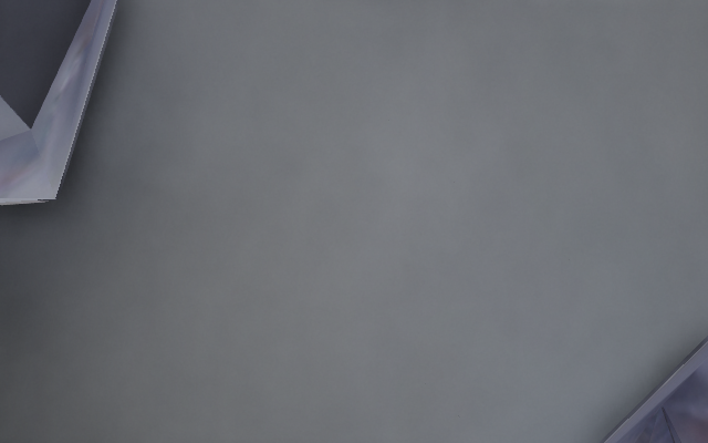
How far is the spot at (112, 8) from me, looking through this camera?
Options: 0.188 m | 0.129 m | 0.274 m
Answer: 0.129 m
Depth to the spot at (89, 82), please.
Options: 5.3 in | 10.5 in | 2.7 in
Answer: 5.3 in
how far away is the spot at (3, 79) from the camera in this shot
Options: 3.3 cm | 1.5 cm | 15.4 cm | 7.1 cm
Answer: 15.4 cm
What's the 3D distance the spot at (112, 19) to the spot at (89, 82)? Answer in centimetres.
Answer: 1.3 cm
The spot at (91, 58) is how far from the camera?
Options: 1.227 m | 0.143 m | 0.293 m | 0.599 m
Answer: 0.143 m
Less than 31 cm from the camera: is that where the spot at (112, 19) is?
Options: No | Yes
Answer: Yes
